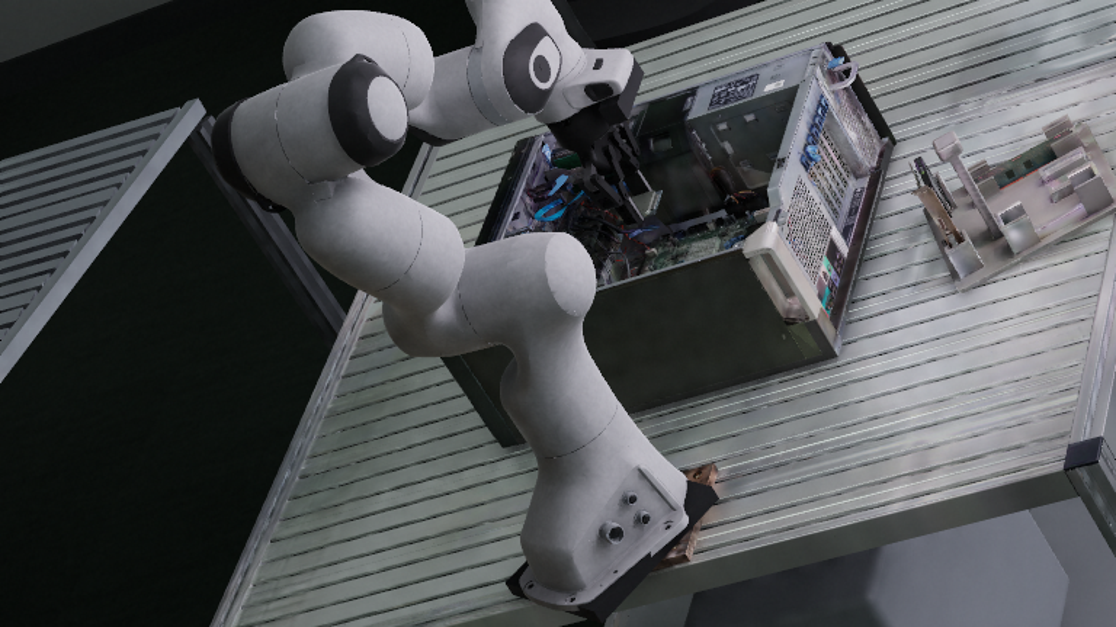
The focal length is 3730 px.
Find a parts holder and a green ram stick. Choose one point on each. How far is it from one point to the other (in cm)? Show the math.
Parts holder: pixel (1010, 216), depth: about 427.9 cm
Green ram stick: pixel (1036, 154), depth: about 437.4 cm
Gap in the image plane: about 8.7 cm
Depth gap = 437.4 - 427.9 = 9.5 cm
Straight-line distance = sqrt(gap in the image plane^2 + depth gap^2) = sqrt(8.7^2 + 9.5^2) = 12.9 cm
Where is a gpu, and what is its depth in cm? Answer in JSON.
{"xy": [948, 231], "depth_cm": 426.4}
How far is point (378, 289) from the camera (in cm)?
388.5
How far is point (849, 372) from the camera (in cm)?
426.9
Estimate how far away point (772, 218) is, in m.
4.297
